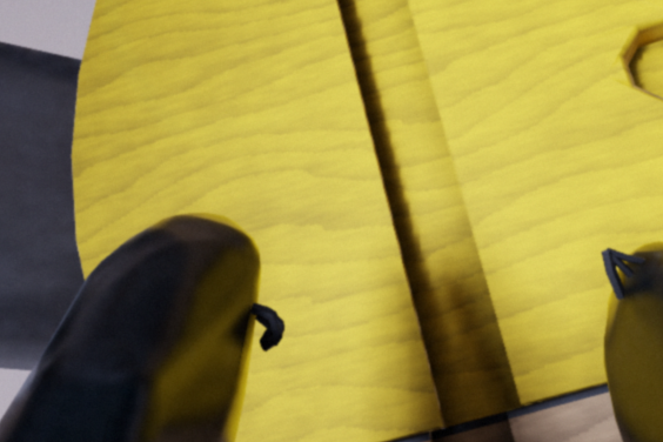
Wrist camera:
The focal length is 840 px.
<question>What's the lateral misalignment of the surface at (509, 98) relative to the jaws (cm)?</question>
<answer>right: 1.3</answer>
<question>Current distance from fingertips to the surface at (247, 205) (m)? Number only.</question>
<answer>0.055</answer>
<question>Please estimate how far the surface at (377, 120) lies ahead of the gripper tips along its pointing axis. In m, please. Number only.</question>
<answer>0.055</answer>
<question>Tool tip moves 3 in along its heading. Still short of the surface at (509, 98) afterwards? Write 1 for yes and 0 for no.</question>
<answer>0</answer>
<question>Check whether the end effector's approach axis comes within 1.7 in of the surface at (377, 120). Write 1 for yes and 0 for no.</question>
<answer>1</answer>
